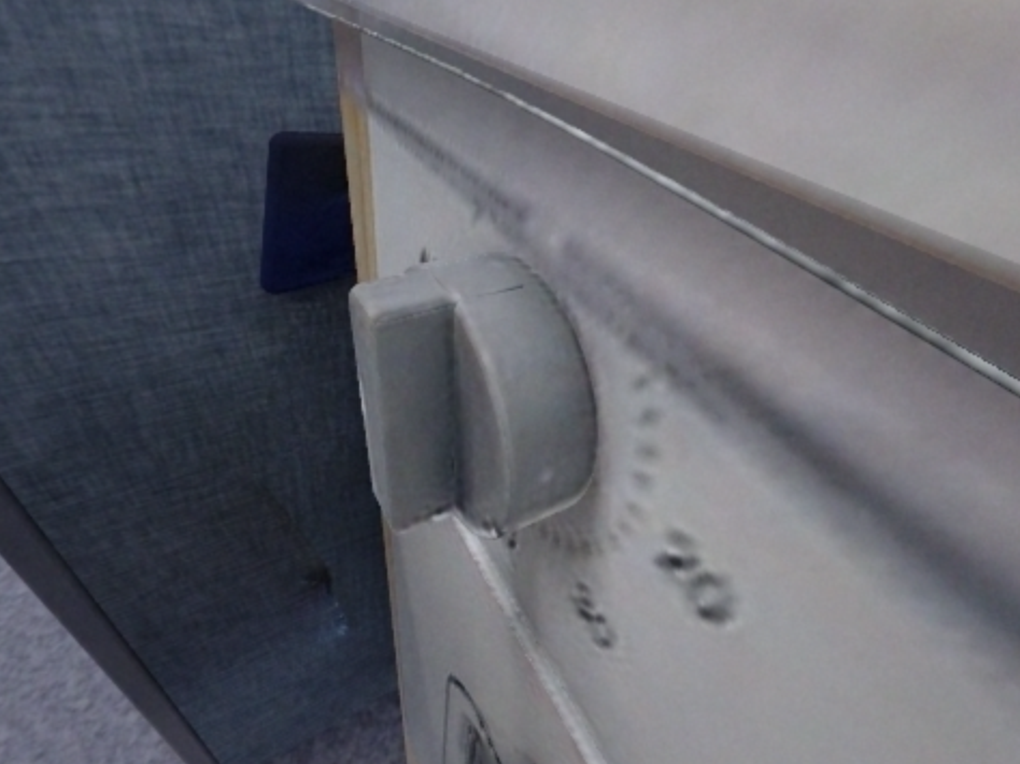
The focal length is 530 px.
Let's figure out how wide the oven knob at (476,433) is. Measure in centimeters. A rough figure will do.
3
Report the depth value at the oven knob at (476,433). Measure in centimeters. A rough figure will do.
7
